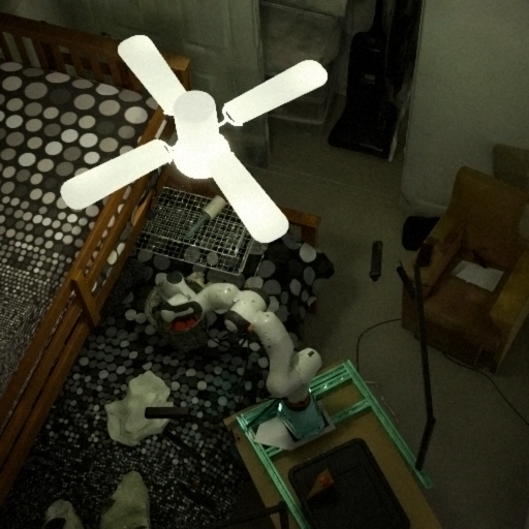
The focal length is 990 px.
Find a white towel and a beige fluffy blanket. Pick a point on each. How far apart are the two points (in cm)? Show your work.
White towel: pixel (153, 390), depth ~ 435.3 cm
Beige fluffy blanket: pixel (121, 514), depth ~ 408.9 cm
Difference in the image plane ~ 48.7 cm
Depth difference = 435.3 - 408.9 = 26.4 cm
Straight-line distance = sqrt(difference in the image plane**2 + depth difference**2) = sqrt(48.7**2 + 26.4**2) = 55.4 cm
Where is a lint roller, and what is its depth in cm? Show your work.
Pixel: (217, 200)
Edge pixels: (188, 236), (222, 198)
Apparent span = sqrt((222 - 188)**2 + (236 - 198)**2) = 51 px
Actual span ~ 23.4 cm
Depth = focal length * actual span / apparent span = 990 * 23.4 / 51 = 454.2 cm
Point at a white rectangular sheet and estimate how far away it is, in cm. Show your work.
Pixel: (469, 275)
Edge pixels: (457, 265), (497, 282)
Apparent span = sqrt((497 - 457)**2 + (282 - 265)**2) = 43 px
Actual span ~ 21.8 cm
Depth = focal length * actual span / apparent span = 990 * 21.8 / 43 = 501.9 cm
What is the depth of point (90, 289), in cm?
378.8
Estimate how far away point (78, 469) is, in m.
4.273
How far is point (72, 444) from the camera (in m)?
4.316
